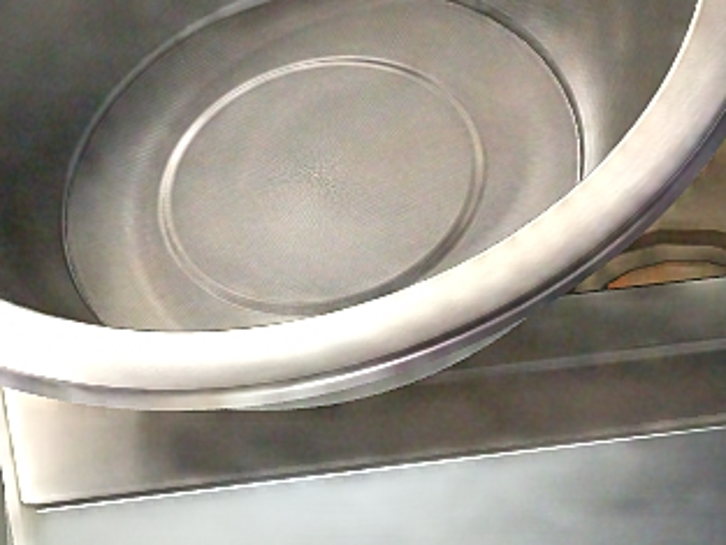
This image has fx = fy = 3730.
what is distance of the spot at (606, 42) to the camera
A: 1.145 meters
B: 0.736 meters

A

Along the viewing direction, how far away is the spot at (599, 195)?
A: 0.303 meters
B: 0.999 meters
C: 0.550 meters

B

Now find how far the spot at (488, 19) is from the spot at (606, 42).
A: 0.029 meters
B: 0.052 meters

B

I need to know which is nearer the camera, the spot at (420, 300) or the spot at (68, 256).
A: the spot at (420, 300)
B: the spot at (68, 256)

A

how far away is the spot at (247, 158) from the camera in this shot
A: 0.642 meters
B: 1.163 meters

B

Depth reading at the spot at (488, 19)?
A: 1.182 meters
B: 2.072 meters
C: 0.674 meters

A

